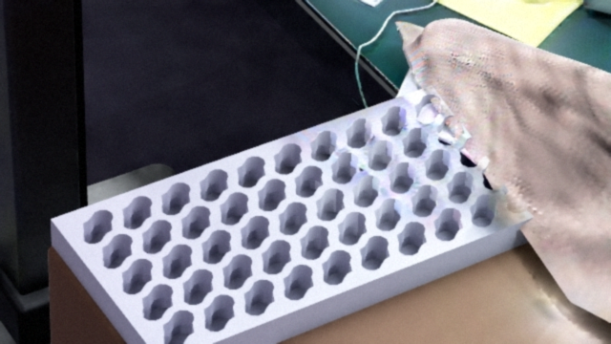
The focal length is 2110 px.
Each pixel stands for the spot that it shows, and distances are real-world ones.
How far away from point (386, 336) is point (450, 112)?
35.9cm

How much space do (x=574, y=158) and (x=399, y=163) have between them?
0.200 meters

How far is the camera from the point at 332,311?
7.432 feet

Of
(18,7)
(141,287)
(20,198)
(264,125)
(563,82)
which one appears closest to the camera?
(141,287)

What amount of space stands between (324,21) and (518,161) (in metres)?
0.457

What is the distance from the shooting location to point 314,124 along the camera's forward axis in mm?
3790

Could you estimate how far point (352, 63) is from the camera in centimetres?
393.5

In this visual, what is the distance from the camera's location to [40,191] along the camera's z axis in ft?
9.579

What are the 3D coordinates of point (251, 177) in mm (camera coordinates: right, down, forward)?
(-63, 6, 2447)

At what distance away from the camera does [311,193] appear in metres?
2.435

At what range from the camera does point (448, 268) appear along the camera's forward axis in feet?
7.658

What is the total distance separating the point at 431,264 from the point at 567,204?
17.6cm

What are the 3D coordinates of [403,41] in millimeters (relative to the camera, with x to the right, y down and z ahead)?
(122, -163, 2635)

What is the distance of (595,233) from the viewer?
7.663ft

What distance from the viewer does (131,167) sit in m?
3.675

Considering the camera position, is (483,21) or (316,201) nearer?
(316,201)

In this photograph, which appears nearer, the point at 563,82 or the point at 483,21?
the point at 563,82

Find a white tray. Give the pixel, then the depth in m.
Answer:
[221,282], 2.259 m
